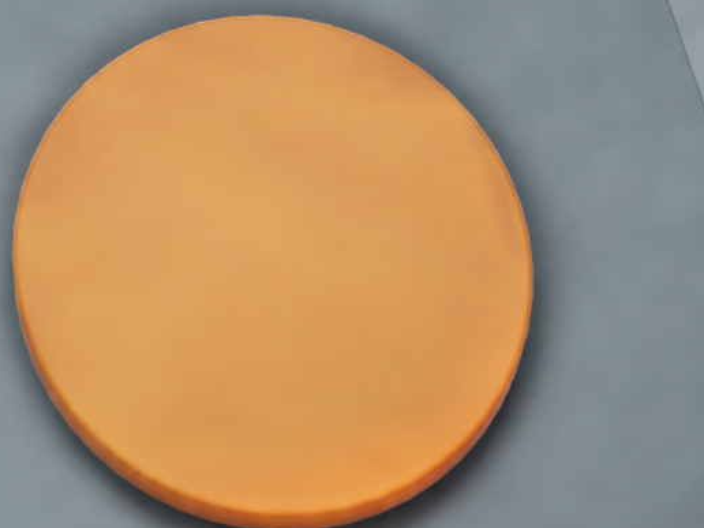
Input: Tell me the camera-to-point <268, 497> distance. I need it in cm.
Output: approx. 45.5 centimeters
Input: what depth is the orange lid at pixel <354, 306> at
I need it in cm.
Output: approx. 46.4 centimeters
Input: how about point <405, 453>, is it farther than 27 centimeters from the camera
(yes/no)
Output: yes
